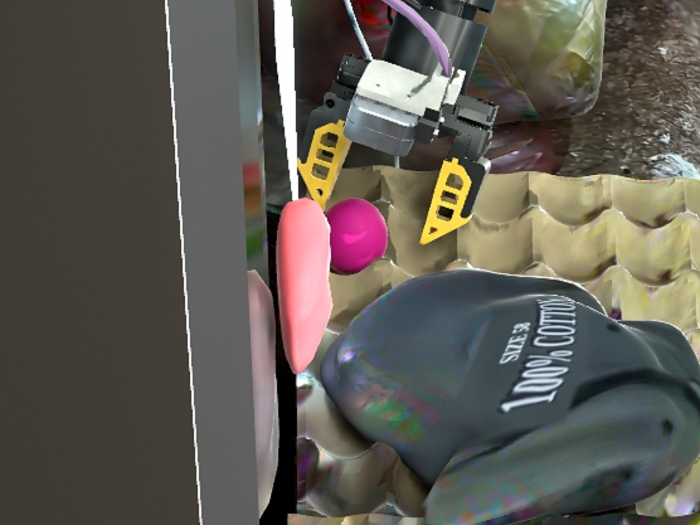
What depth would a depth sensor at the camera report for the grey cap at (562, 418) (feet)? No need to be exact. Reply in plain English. That's 7 feet.
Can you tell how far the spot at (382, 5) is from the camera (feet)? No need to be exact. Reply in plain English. Maybe 8 feet.
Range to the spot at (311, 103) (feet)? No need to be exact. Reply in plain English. About 8 feet from the camera.
